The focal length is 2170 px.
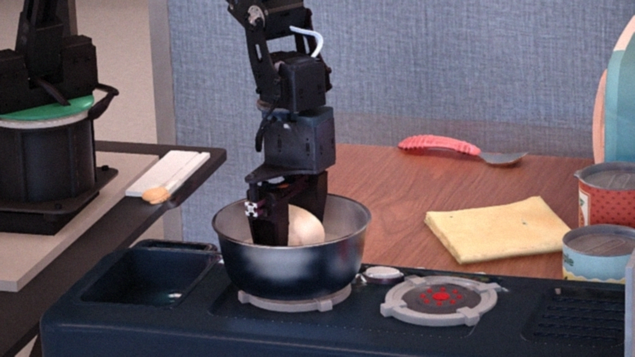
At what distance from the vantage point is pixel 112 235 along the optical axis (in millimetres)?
1882

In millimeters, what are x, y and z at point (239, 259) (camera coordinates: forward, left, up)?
(1575, 57, -59)

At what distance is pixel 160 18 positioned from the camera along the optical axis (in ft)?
7.416

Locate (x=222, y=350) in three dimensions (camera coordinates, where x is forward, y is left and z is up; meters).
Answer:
(1.545, 0.068, -0.123)

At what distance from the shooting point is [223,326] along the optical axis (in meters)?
1.556

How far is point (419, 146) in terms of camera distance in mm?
2027

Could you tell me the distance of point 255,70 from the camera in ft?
5.102

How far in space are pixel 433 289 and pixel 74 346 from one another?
267 millimetres

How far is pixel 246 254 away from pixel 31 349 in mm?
1912

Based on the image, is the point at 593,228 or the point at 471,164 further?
the point at 471,164

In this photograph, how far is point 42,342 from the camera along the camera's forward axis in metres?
1.593

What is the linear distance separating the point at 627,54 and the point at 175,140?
0.662 meters

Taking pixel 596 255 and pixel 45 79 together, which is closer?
pixel 596 255

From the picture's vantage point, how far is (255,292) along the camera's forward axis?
158.4 cm

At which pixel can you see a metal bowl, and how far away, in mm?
(328, 268), 1570 mm

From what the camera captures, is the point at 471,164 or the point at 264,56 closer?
the point at 264,56

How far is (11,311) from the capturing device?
172.8 cm

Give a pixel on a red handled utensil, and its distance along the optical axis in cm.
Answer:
(414, 145), 203.0 cm

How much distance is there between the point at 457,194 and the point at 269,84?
0.422 m
